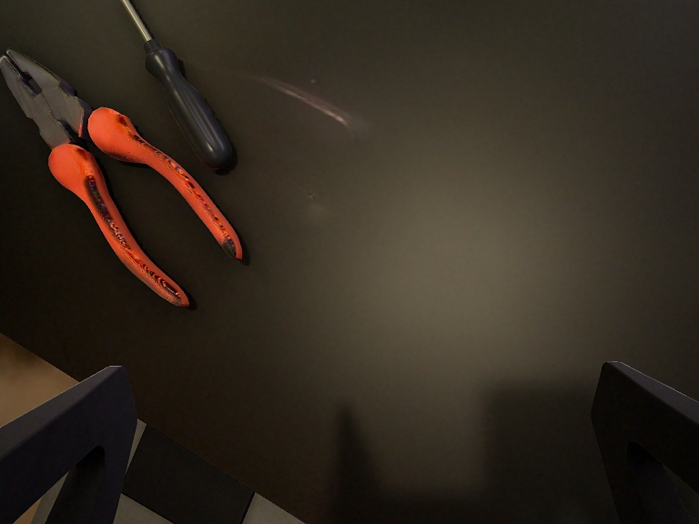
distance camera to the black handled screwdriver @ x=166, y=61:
30 cm
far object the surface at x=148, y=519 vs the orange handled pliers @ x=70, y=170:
The surface at x=148, y=519
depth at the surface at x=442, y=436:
26 cm
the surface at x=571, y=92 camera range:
27 cm
